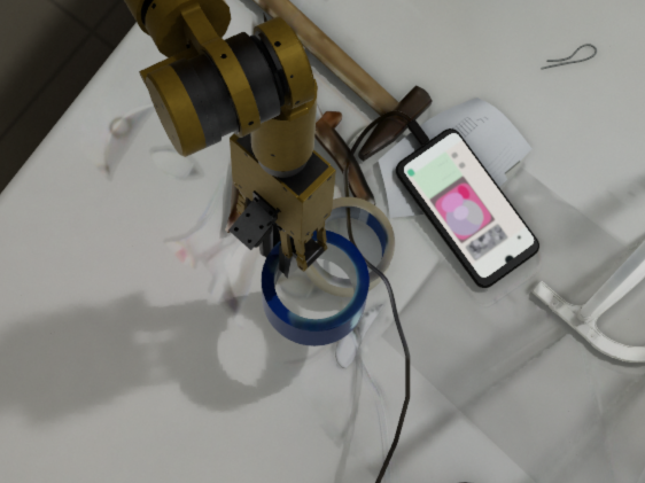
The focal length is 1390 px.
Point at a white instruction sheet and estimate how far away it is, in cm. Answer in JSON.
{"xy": [498, 137], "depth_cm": 149.6}
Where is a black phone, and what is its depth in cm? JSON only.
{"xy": [498, 232], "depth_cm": 147.6}
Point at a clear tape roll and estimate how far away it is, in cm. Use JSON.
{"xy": [371, 211], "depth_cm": 144.0}
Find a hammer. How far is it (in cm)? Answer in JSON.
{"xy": [328, 52], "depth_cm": 149.2}
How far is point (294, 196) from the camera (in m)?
1.121
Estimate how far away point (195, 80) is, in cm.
94.5
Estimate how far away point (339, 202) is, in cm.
144.0
